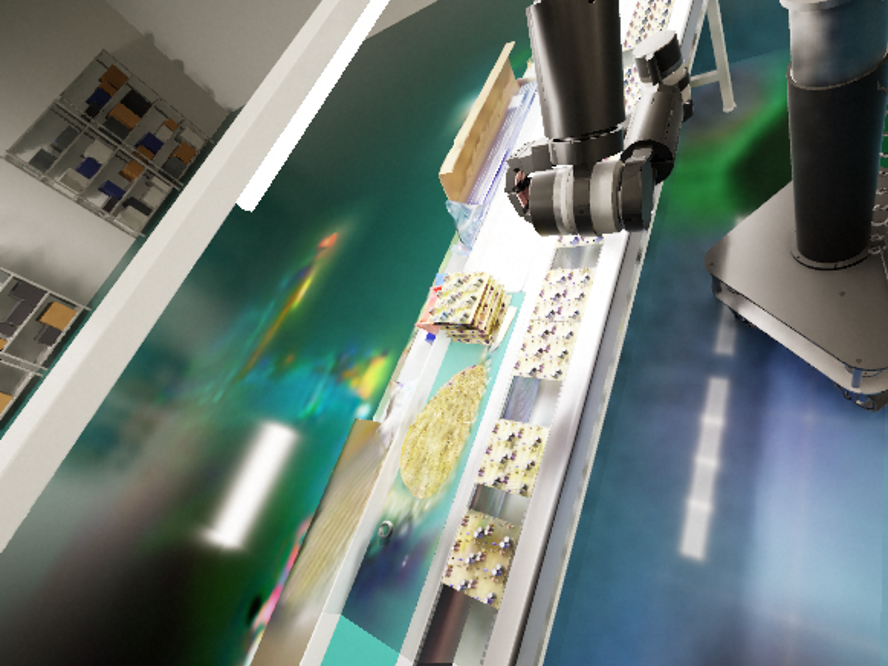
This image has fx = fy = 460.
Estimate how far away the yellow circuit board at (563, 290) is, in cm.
120.6
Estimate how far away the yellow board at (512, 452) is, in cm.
99.9
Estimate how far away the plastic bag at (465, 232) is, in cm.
146.4
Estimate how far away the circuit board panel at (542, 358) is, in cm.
111.0
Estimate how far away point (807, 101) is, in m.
0.92
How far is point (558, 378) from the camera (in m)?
1.05
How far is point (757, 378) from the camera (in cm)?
162.0
